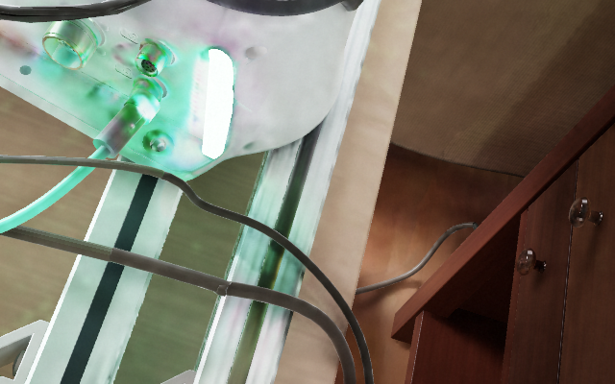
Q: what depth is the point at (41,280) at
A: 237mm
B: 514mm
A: B: 514mm
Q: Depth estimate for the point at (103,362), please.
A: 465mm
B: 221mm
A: A: 465mm
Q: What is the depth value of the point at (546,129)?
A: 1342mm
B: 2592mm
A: A: 1342mm
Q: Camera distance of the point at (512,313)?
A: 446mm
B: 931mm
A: B: 931mm
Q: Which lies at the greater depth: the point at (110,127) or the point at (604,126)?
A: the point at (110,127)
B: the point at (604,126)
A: B: the point at (604,126)
